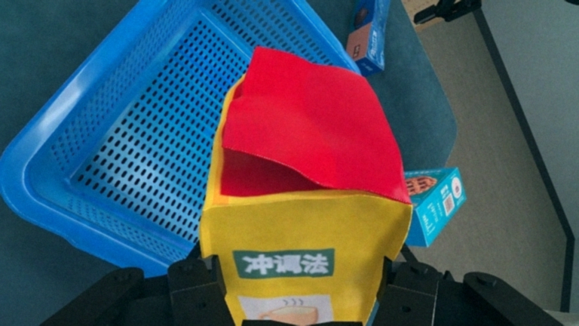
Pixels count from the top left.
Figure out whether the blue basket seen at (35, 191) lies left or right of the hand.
The lateral correction needed for the blue basket seen at (35, 191) is to the left.
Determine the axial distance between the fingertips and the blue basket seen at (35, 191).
The forward offset of the blue basket seen at (35, 191) from the gripper's fingertips along the tool axis is 64 mm.
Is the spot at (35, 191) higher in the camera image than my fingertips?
Yes.
